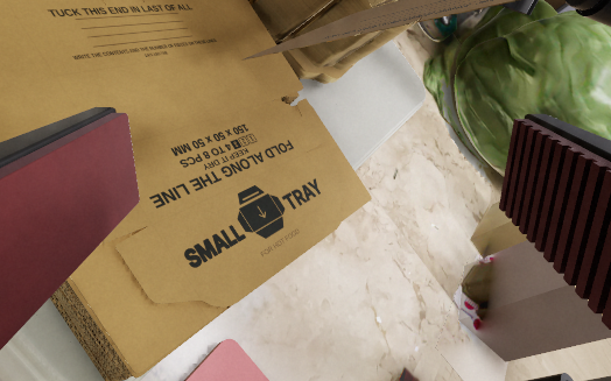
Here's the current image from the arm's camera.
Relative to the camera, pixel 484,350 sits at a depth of one thousand eight hundred three millimetres.
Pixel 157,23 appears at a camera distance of three hundred fifty-five millimetres.
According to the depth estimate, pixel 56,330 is two hundred fifty-nine millimetres from the camera.
